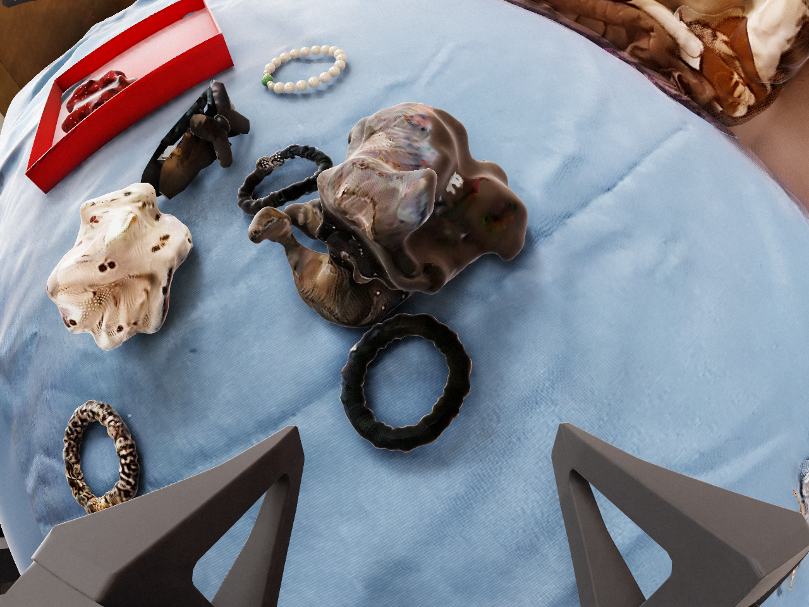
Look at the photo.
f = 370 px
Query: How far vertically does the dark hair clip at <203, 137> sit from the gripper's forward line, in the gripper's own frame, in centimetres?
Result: up: 11
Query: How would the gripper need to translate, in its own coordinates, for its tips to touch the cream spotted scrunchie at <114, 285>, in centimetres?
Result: left: 15; up: 3; forward: 5
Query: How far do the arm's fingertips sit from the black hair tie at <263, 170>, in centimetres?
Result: 18
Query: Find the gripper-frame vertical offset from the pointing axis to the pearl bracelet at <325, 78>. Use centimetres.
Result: up: 15
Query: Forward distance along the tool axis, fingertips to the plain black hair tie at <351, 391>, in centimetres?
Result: 4
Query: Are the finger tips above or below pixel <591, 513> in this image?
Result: above
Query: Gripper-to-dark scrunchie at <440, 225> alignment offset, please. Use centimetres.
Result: right: 0; up: 5
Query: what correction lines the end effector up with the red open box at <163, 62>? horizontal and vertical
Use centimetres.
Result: left: 28; up: 23
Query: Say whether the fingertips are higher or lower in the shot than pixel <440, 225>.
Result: lower
